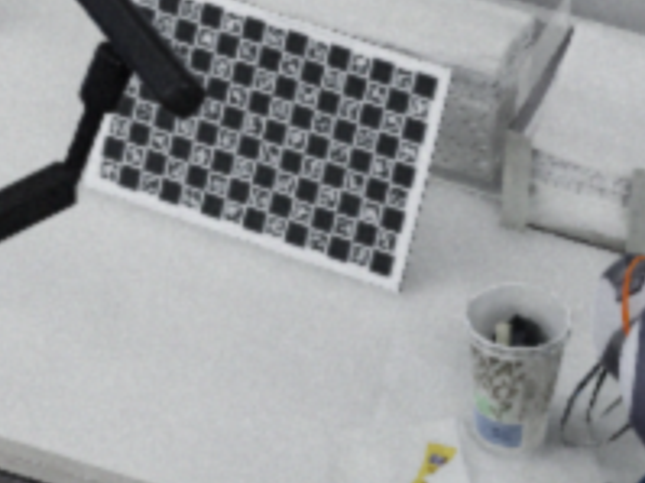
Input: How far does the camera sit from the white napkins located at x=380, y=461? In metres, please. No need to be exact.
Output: 4.1 metres.
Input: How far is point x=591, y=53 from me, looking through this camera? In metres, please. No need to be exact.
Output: 4.3 metres.
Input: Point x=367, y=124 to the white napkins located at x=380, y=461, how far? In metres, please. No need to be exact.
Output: 0.3 metres.
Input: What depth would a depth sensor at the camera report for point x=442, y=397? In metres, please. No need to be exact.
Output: 4.1 metres.
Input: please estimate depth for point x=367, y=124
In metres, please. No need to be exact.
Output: 4.2 metres.
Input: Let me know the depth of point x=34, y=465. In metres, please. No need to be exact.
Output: 4.1 metres.
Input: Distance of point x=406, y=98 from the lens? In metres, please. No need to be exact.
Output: 4.2 metres.
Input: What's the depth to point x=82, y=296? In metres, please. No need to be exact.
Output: 4.2 metres.
